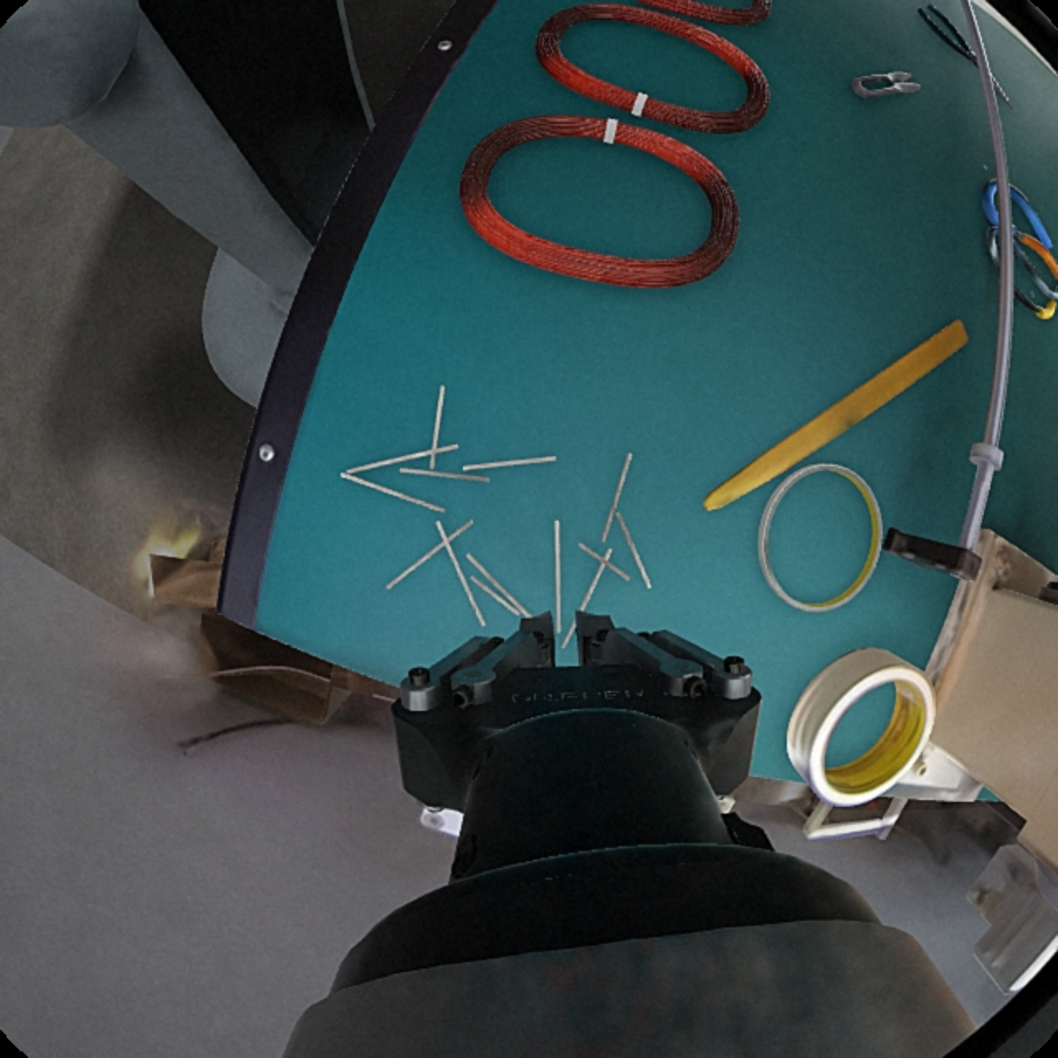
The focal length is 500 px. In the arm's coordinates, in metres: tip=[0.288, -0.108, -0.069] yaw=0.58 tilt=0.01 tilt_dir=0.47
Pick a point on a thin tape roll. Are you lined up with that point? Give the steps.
Thin tape roll: pixel (876, 523)
Going straight down, the gripper lands at: (560, 602)
Offset right in the image ≈ 0.182 m
Offset up in the image ≈ 0.037 m
Image right, in the arm's axes = (cos(yaw), sin(yaw)) = (cos(0.58), sin(0.58)) = (0.836, 0.548)
Image up, in the arm's axes = (-sin(yaw), cos(yaw)) = (-0.548, 0.836)
Move = offset right × image right + offset up × image up = 0.182 × (0.836, 0.548) + 0.037 × (-0.548, 0.836) = (0.132, 0.131) m
Goal = tip + move = (0.288, -0.108) + (0.132, 0.131) = (0.420, 0.023) m
Distance to move = √(0.132² + 0.131²) = 0.186 m
Lined up (within 0.02 m)? 0.186 ≥ 0.02, so no
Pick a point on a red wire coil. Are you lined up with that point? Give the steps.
Red wire coil: pixel (698, 262)
Going straight down, the gripper lands at: (560, 602)
Offset right in the image ≈ 0.073 m
Offset up in the image ≈ 0.172 m
Image right, in the arm's axes = (cos(yaw), sin(yaw)) = (cos(0.58), sin(0.58)) = (0.836, 0.548)
Image up, in the arm's axes = (-sin(yaw), cos(yaw)) = (-0.548, 0.836)
Move = offset right × image right + offset up × image up = 0.073 × (0.836, 0.548) + 0.172 × (-0.548, 0.836) = (-0.033, 0.184) m
Goal = tip + move = (0.288, -0.108) + (-0.033, 0.184) = (0.255, 0.076) m
Distance to move = √((-0.033)² + 0.184²) = 0.187 m
Lined up (within 0.02 m)? 0.187 ≥ 0.02, so no
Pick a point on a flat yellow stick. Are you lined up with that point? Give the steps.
Flat yellow stick: pixel (810, 443)
Going straight down, the gripper lands at: (560, 602)
Offset right in the image ≈ 0.136 m
Offset up in the image ≈ 0.080 m
Image right, in the arm's axes = (cos(yaw), sin(yaw)) = (cos(0.58), sin(0.58)) = (0.836, 0.548)
Image up, in the arm's axes = (-sin(yaw), cos(yaw)) = (-0.548, 0.836)
Move = offset right × image right + offset up × image up = 0.136 × (0.836, 0.548) + 0.080 × (-0.548, 0.836) = (0.070, 0.141) m
Goal = tip + move = (0.288, -0.108) + (0.070, 0.141) = (0.358, 0.033) m
Distance to move = √(0.070² + 0.141²) = 0.157 m
Lined up (within 0.02 m)? 0.157 ≥ 0.02, so no
